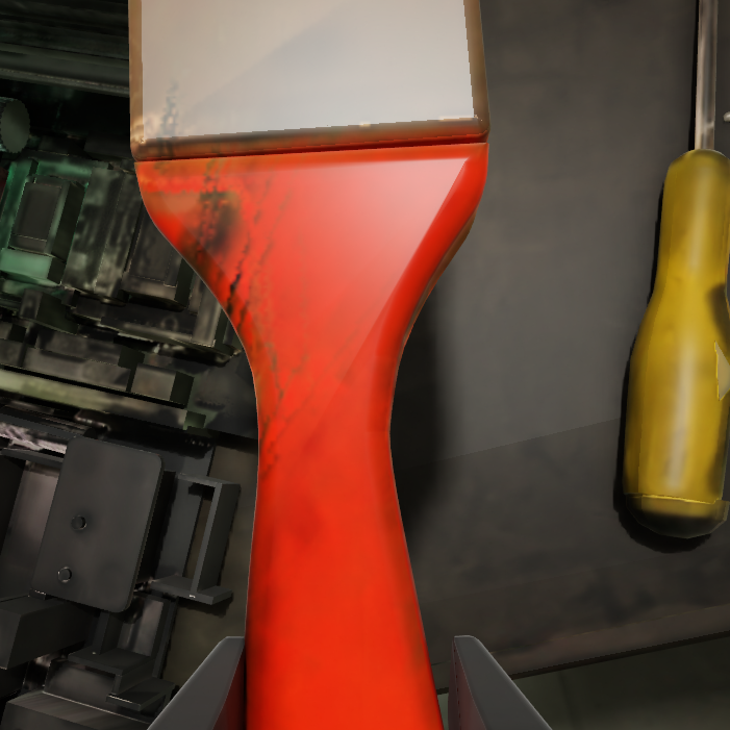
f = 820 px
Q: Would you say the spot at pixel (92,647) sits under 5 inches away from the camera? Write 1 for yes and 0 for no.
A: 0
Q: Which one is closer up, the spot at pixel (91,324) or the yellow screwdriver at (685,448)?
A: The yellow screwdriver at (685,448).
Q: Give me the depth of the spot at pixel (45,283). A rough figure will do.
A: About 9 inches.
Q: Taking depth into account, what's the distance between the spot at pixel (92,647) and the spot at pixel (45,283)? A rough figure will do.
A: About 4 inches.
Q: For this image, is the spot at pixel (155,374) less than 4 inches away from the camera? Write 1 for yes and 0 for no.
A: 0
Q: Need to know the nearer one: the spot at pixel (152,647) or the spot at pixel (477,679).
A: The spot at pixel (477,679).
Q: Estimate, in the real 3D scene, the distance from the spot at pixel (477,679) to the yellow screwdriver at (685,448). A rough figure will do.
A: About 5 inches.
